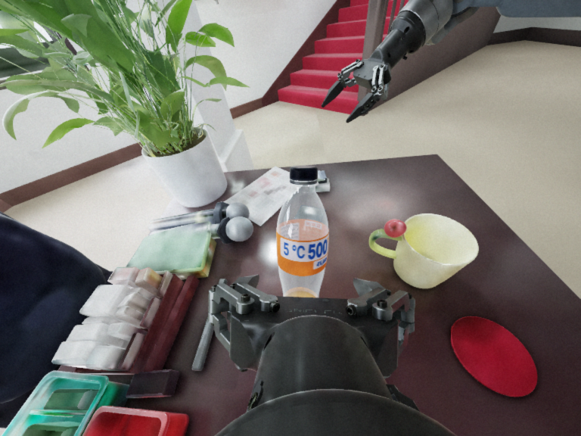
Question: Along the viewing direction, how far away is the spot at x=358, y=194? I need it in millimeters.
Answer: Approximately 505 mm.

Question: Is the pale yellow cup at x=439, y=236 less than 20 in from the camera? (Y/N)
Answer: Y

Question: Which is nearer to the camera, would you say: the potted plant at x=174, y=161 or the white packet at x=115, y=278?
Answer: It's the white packet.

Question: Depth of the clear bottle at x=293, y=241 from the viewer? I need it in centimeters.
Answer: I'd say 21 cm.

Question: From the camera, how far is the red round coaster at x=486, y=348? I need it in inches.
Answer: The depth is 10 in.

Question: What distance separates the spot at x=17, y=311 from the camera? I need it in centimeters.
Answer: 47 cm.

